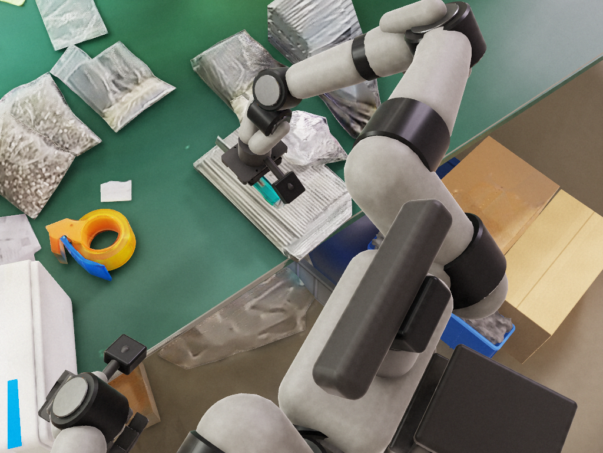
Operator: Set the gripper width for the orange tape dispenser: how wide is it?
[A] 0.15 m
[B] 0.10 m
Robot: [A] 0.15 m
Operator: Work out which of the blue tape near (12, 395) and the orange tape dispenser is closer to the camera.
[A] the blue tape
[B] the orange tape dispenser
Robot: [A] the blue tape
